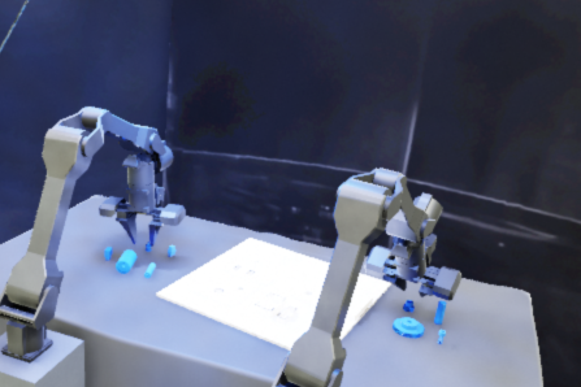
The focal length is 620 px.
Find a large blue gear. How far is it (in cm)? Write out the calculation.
Position in the image: (410, 329)
Opposite edges: (393, 322), (423, 332)
Size in the image = √((423 - 393)² + (332 - 322)²) = 32 px
Actual size ≈ 6.1 cm
Distance from the camera = focal length · actual size / size in the image = 620 · 6.1 / 32 = 118.2 cm
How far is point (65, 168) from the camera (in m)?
1.064
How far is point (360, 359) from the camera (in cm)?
115.6
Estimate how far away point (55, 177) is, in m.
1.071
